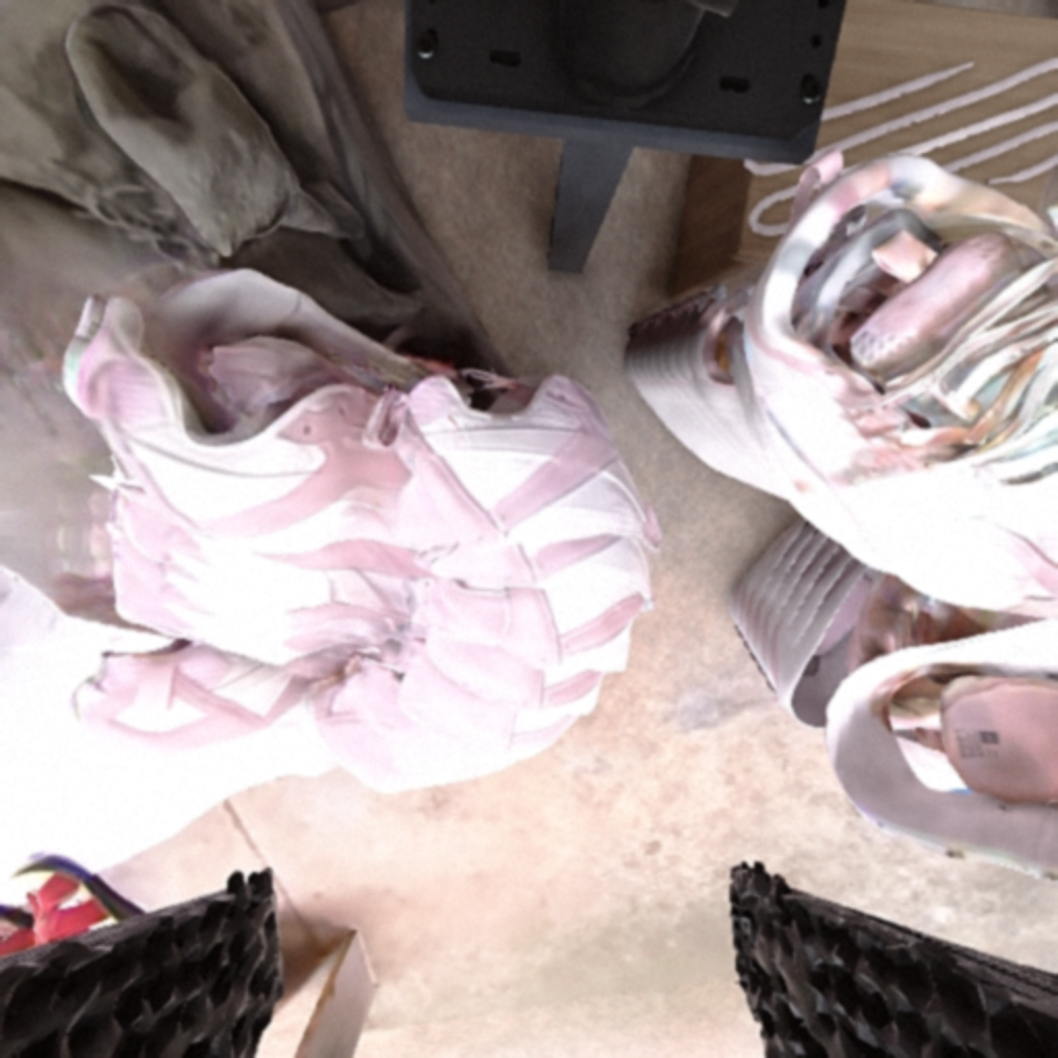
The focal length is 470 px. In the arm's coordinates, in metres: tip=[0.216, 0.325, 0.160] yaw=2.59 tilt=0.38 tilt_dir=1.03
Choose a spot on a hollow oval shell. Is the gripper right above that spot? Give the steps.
Hollow oval shell: pixel (1017, 722)
Spot straight below the gripper: (522, 563)
Error right in the picture ≈ 0.341 m
Error up in the picture ≈ -0.141 m
Picture right, in the arm's axes = (cos(yaw), sin(yaw)) = (cos(2.59), sin(2.59)) = (-0.852, 0.524)
Picture up, in the arm's axes = (-sin(yaw), cos(yaw)) = (-0.524, -0.852)
Move = error right * picture right + error up * picture up = 0.341 * (-0.852, 0.524) + (-0.141) * (-0.524, -0.852) = (-0.217, 0.299) m
Goal = tip + move = (0.216, 0.325) + (-0.217, 0.299) = (-0.001, 0.624) m
Distance to move = sqrt((-0.217)^2 + 0.299^2) = 0.369 m
Lined up (within 0.02 m)? 0.369 >= 0.02, so no
